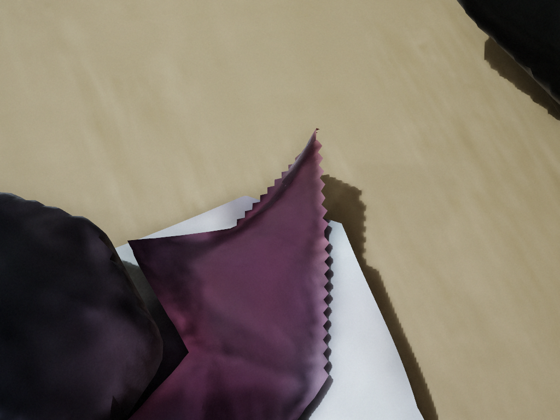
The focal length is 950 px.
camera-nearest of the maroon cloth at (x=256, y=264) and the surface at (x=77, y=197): the maroon cloth at (x=256, y=264)
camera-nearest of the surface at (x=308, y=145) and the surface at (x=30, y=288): the surface at (x=30, y=288)
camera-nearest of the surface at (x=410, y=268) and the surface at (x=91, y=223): the surface at (x=91, y=223)
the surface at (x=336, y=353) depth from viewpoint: 26.0 centimeters
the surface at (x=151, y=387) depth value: 26.7 centimeters
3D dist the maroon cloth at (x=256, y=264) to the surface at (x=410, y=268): 5.7 centimeters
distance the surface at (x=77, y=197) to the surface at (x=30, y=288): 7.3 centimeters
